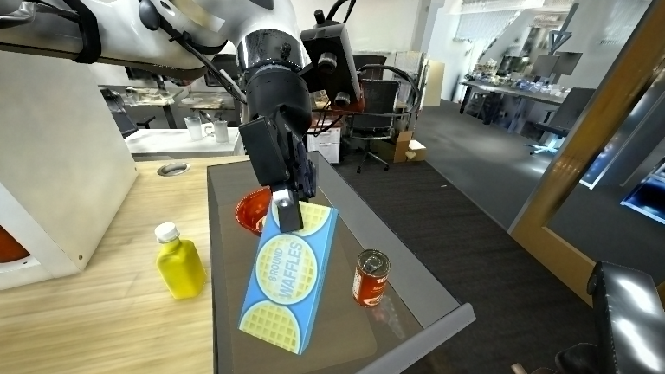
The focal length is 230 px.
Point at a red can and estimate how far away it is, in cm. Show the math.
Position in the image: (373, 264)
Endpoints: (367, 308), (376, 249)
Span in pixels = √((376 - 367)² + (308 - 249)²) = 60 px
Physical span ≈ 9.9 cm
Distance = focal length · physical span / span in pixels = 230 · 9.9 / 60 = 38.0 cm
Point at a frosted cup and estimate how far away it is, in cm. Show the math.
Position in the image: (196, 132)
Endpoints: (191, 116), (197, 141)
Span in pixels = √((197 - 191)² + (141 - 116)²) = 26 px
Physical span ≈ 11.3 cm
Distance = focal length · physical span / span in pixels = 230 · 11.3 / 26 = 100.0 cm
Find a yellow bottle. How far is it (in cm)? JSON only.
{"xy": [178, 267], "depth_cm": 34.6}
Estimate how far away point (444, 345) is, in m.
1.27
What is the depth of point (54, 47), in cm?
19.9
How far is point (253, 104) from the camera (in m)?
0.25
